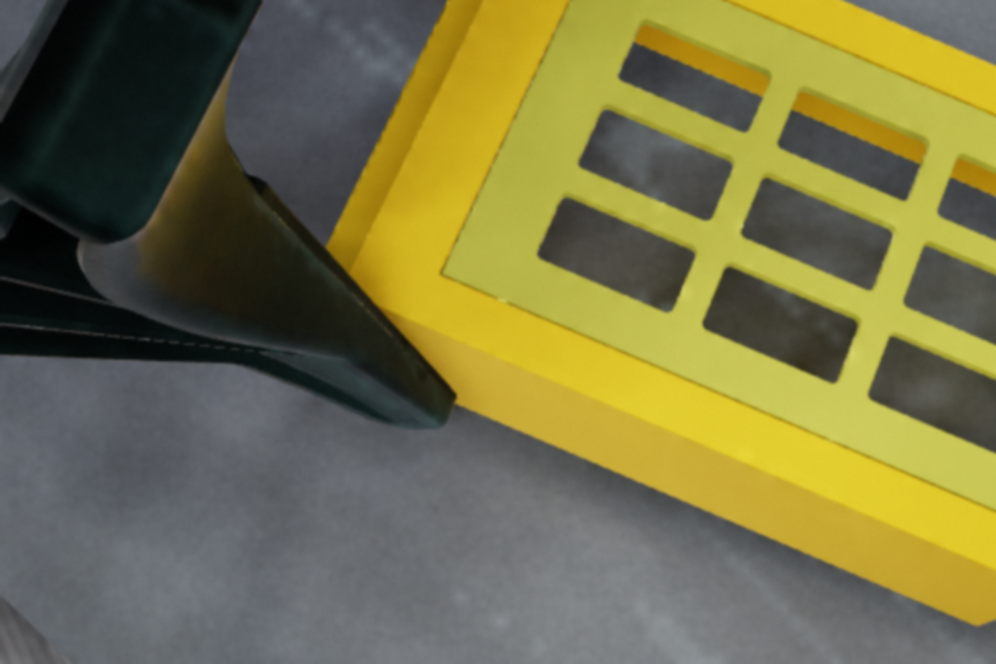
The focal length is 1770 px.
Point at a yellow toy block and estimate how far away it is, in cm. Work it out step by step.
Location: (836, 457)
Opposite edges: (664, 492), (869, 11)
Apparent span = √((869 − 664)² + (492 − 11)²) = 523 px
True span ≈ 6.9 cm
Depth = focal length × true span / apparent span = 1770 × 6.9 / 523 = 23.4 cm
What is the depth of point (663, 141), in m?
0.28
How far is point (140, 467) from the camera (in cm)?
26.2
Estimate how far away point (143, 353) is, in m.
0.23
